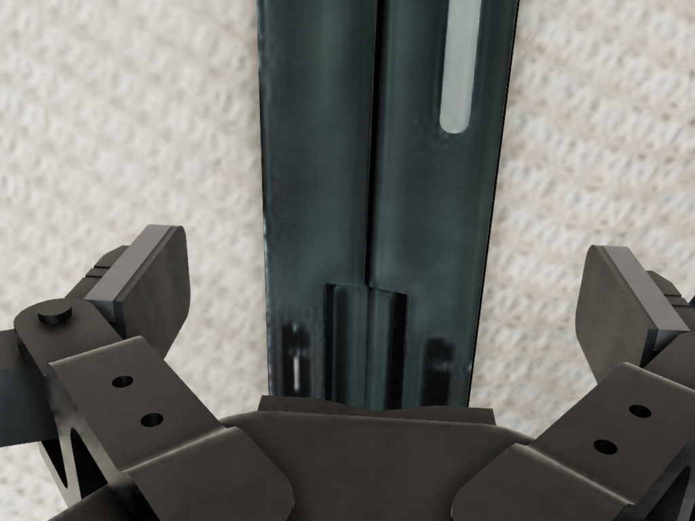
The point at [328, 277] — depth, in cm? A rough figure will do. Somewhere near 20 centimetres.
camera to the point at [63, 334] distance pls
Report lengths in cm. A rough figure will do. I'd estimate 10 centimetres.
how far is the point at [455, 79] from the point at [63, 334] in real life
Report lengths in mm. Straight line: 112 millimetres.
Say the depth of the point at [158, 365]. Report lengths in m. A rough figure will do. It's roughly 0.09 metres from the lens.
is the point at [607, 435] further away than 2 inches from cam Yes.
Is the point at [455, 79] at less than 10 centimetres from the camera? No.
